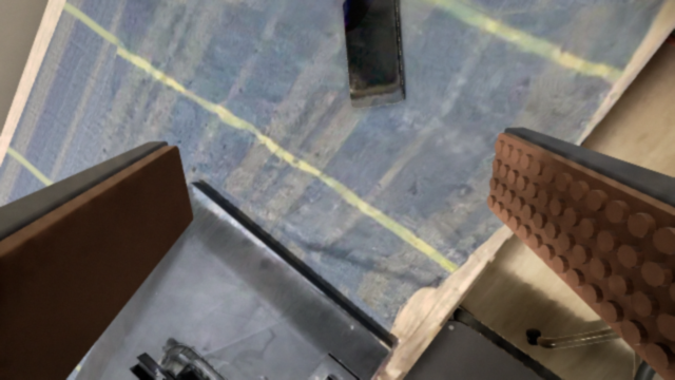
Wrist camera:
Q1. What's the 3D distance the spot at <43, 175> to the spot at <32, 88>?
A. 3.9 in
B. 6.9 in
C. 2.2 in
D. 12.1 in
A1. B. 6.9 in

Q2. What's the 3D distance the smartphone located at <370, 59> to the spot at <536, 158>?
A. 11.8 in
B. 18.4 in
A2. B. 18.4 in

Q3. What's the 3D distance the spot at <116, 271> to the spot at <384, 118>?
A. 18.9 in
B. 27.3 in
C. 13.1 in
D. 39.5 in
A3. A. 18.9 in

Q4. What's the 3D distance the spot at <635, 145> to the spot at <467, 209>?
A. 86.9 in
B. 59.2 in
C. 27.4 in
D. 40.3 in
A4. D. 40.3 in

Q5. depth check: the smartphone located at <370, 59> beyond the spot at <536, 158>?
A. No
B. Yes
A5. B. Yes

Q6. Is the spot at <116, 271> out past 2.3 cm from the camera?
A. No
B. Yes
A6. B. Yes

